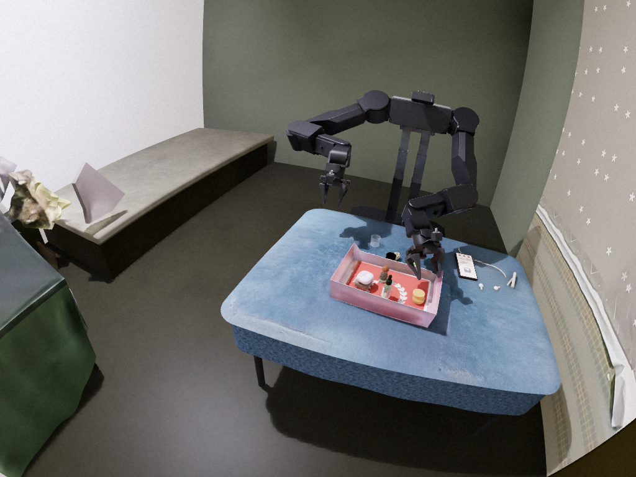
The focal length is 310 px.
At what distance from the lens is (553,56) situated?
1.42 meters

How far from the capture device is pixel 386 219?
1.61m

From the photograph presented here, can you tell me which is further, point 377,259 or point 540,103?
point 540,103

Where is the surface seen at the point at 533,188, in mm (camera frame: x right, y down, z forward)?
(1501, -348, 1752)

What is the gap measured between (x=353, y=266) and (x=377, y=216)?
2.940ft

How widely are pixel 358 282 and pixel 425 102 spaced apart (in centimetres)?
76.2

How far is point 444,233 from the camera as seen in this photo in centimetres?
175.6

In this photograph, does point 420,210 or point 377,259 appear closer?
point 420,210

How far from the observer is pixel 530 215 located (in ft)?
5.73

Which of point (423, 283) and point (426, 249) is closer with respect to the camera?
point (426, 249)

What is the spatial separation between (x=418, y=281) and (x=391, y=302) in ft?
0.74

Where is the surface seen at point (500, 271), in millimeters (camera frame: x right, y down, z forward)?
(722, 129, 1061)

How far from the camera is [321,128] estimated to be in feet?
3.85

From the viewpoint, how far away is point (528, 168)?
1.89 metres

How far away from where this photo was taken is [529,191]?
1824 millimetres

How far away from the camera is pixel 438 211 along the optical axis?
100.3 centimetres

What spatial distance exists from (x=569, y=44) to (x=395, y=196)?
1.58 m
